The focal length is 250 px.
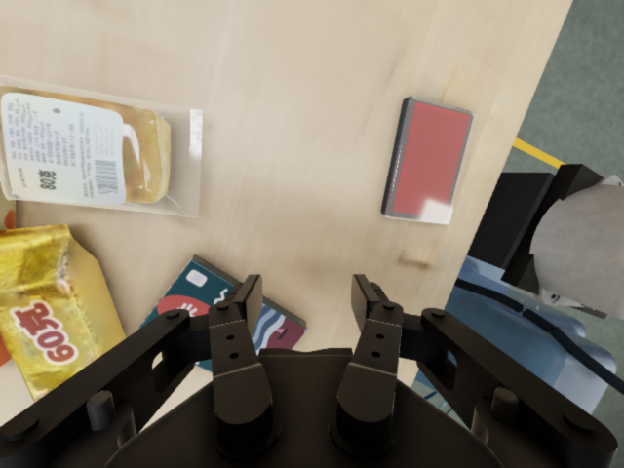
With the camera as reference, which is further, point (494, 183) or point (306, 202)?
point (494, 183)

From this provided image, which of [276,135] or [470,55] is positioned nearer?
[276,135]

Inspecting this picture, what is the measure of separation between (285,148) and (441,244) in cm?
22.4

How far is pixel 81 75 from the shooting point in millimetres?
205

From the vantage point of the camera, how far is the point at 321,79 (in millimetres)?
244

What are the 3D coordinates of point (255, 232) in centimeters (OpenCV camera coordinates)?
(-5.9, -0.2, 26.5)

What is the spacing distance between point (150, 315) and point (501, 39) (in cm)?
46.3

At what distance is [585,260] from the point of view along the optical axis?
286 millimetres

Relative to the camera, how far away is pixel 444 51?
0.263 meters

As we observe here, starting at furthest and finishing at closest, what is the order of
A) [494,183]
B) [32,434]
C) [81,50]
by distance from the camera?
[494,183], [81,50], [32,434]

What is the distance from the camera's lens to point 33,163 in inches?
6.70

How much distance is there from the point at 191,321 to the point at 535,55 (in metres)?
0.427

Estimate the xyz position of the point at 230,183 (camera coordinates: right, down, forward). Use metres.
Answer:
(-0.080, -0.049, 0.249)

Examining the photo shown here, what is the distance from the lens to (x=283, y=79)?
0.237 m

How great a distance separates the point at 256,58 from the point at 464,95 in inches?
8.82

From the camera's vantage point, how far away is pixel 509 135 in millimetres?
304

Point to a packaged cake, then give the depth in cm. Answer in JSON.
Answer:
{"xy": [104, 164], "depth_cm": 17.9}

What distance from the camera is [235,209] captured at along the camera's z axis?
0.255 meters
